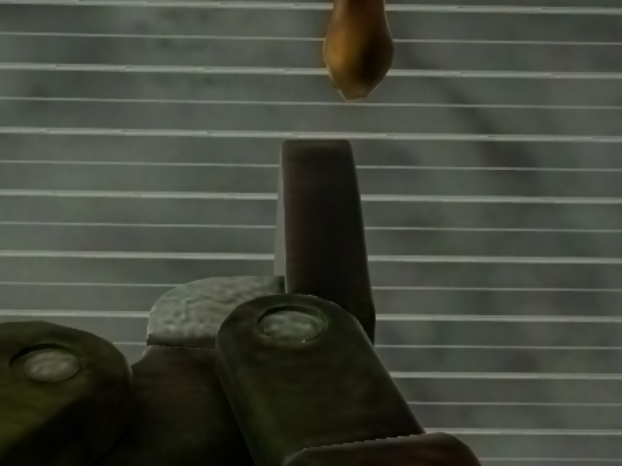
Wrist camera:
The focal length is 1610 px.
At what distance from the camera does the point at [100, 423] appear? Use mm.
113 millimeters

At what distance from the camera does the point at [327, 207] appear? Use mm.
149 millimeters

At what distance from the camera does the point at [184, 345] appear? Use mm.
132 millimeters

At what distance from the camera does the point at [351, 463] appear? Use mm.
99 millimeters

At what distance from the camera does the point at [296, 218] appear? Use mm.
146 millimeters

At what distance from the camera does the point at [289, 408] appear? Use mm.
111 millimeters

